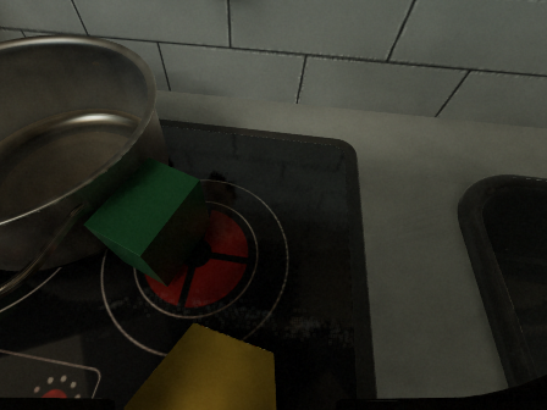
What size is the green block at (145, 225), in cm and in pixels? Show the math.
Real size ≈ 4.8 cm
Edges: (122, 261), (182, 172)
Size in pixels = √((182 − 122)² + (261 − 172)²) = 107 px
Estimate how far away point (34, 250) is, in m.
0.10
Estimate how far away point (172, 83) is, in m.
0.20
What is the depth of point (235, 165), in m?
0.16
